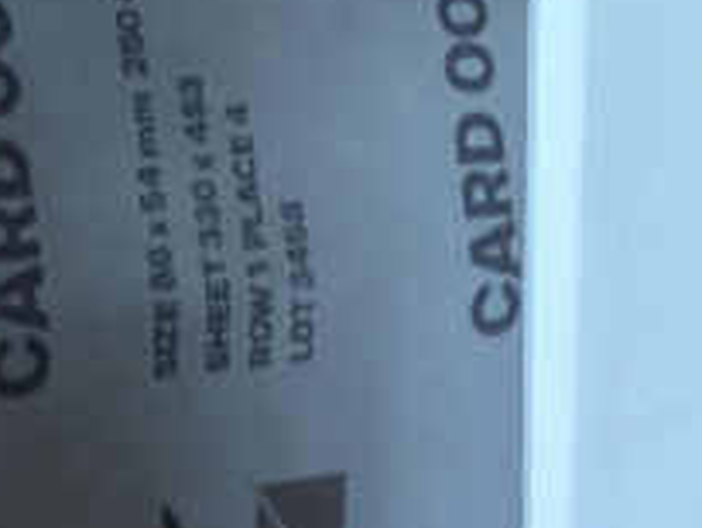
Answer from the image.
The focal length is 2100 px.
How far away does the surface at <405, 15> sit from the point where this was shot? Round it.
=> About 23 cm.
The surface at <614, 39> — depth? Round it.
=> Close to 19 cm.
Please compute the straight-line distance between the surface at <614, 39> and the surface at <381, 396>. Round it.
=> About 5 cm apart.
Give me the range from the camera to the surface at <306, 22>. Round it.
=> 22 cm or so.
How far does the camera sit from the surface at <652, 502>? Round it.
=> Roughly 22 cm from the viewpoint.
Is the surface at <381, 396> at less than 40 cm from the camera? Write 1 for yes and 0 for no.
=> 1
